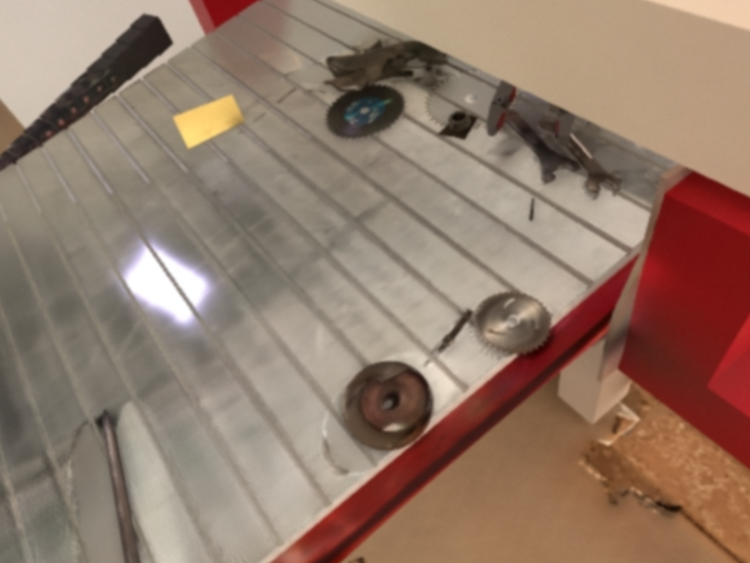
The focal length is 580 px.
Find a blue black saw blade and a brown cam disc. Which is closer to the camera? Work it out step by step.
Blue black saw blade: pixel (337, 120), depth ≈ 135.1 cm
Brown cam disc: pixel (408, 381), depth ≈ 89.9 cm
Comparison: 89.9 < 135.1
Answer: brown cam disc
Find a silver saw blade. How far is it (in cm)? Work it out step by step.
Location: (501, 338)
Edge pixels: (480, 307), (546, 340)
Size in the image = √((546 - 480)² + (340 - 307)²) = 74 px
True size ≈ 11.4 cm
Depth = focal length · true size / size in the image = 580 · 11.4 / 74 = 89.4 cm
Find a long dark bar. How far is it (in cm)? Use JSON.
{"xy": [108, 428], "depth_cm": 102.3}
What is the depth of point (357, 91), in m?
1.39
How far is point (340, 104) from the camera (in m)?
1.38
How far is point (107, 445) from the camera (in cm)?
100.2
